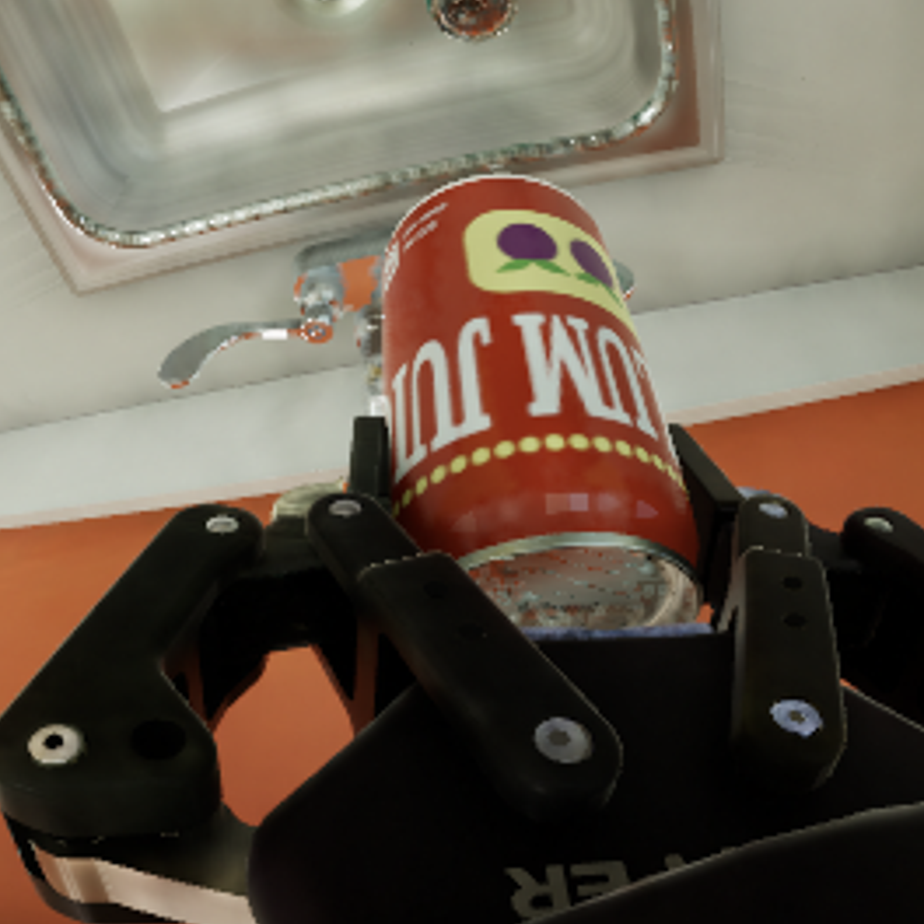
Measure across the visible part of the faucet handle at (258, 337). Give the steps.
Actual size ≈ 11.9 cm
Opposite edges: (158, 369), (331, 315)
Size in pixels = √((331 − 158)² + (369 − 315)²) = 181 px
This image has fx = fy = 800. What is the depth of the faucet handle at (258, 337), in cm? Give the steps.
Depth = focal length × actual size / size in pixels = 800 × 11.9 / 181 = 52.6 cm
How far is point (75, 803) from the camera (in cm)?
6.6
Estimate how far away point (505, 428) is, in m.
0.126
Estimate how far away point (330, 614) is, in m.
0.117
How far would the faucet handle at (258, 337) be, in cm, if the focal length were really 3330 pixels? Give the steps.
Depth = focal length × actual size / size in pixels = 3330 × 11.9 / 181 = 218.9 cm
